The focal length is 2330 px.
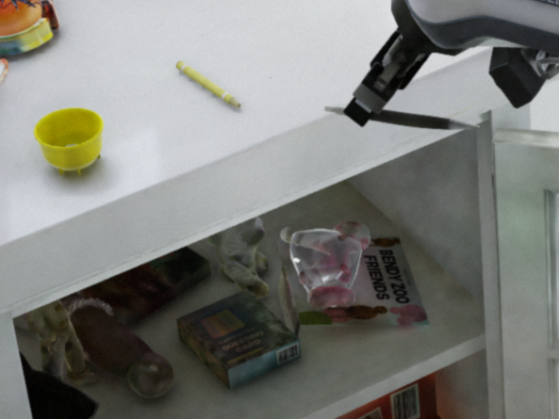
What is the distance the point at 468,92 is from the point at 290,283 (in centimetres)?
39.8

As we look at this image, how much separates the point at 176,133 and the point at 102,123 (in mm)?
76

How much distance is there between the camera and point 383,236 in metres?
2.509

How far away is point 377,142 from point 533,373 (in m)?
0.374

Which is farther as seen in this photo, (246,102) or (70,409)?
(70,409)

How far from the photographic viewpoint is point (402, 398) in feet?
8.306

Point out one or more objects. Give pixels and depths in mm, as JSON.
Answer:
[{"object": "beige figurine", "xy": [46, 322], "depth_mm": 2284}, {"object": "yellow bowl", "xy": [68, 124], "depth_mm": 2012}, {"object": "toy", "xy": [349, 291], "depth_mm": 2387}, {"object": "dark pen", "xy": [399, 119], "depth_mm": 1933}]

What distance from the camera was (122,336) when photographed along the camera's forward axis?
2343 millimetres

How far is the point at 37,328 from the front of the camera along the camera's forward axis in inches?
89.59

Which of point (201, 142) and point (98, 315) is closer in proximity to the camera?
point (201, 142)

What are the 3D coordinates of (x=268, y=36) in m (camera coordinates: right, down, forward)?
(-0.010, -0.159, 2.137)

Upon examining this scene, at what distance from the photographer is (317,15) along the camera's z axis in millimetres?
2158

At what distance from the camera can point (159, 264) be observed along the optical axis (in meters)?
2.480

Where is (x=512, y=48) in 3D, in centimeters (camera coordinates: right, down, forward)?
(18.0, -12.5, 179.4)

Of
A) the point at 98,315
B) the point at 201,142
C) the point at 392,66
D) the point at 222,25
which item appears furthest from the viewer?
the point at 98,315

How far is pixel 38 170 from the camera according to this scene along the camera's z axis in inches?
78.70

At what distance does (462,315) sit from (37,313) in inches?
17.46

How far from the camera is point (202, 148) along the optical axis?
2005mm
